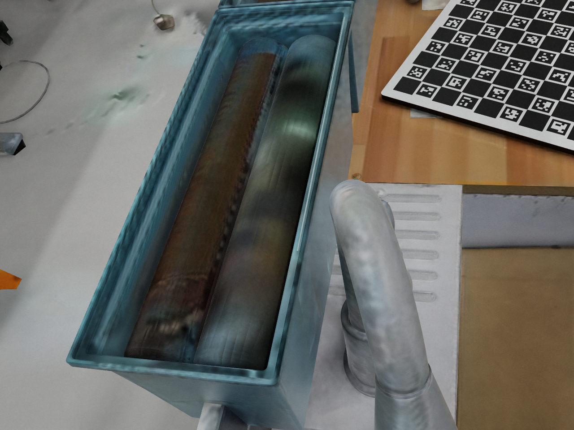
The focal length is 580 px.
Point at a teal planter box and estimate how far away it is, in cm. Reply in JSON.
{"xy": [263, 104], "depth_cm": 36.8}
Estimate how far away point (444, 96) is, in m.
0.53
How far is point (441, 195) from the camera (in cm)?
47.9
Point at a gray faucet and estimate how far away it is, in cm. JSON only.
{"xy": [393, 302], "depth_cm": 19.6}
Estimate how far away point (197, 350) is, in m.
0.27
